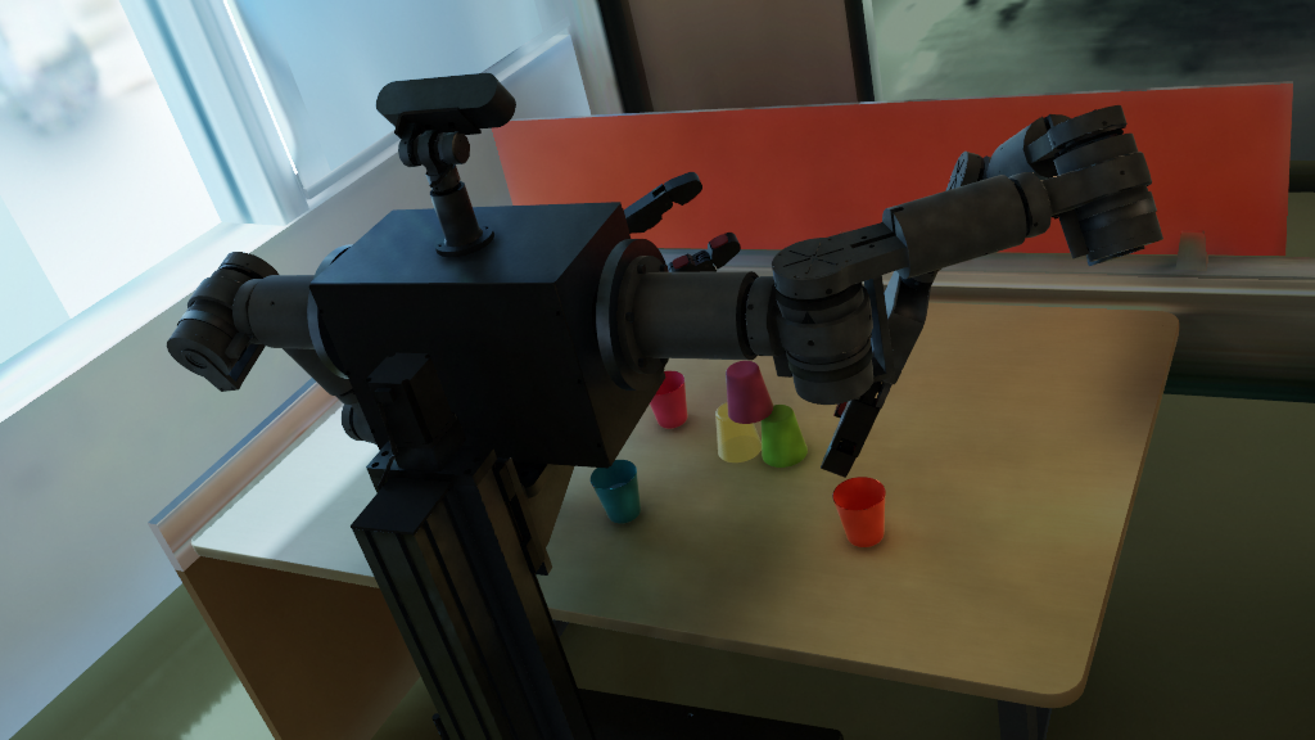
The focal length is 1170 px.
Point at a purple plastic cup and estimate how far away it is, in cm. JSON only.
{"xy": [742, 406], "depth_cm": 187.8}
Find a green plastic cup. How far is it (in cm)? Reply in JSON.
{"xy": [783, 449], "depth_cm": 189.7}
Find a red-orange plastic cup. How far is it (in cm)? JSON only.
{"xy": [868, 513], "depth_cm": 166.3}
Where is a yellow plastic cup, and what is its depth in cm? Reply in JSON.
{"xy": [728, 438], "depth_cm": 193.2}
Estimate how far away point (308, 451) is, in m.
2.28
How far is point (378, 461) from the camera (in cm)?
127.7
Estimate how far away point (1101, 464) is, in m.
1.75
